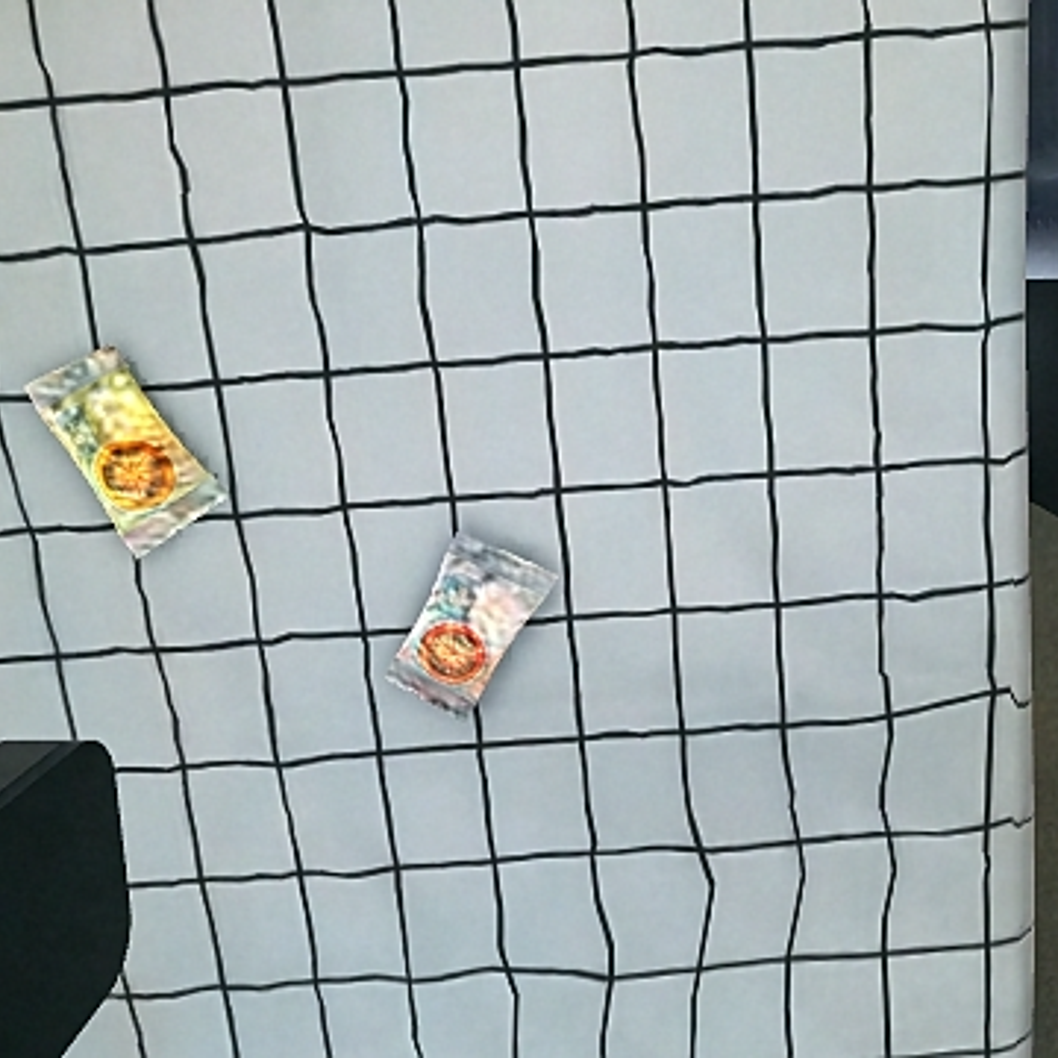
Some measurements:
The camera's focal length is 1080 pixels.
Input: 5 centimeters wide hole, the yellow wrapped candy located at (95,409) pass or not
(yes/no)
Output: yes
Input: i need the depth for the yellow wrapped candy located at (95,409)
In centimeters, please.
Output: 36.6 centimeters
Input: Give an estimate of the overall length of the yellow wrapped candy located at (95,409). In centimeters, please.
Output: 6.5 centimeters
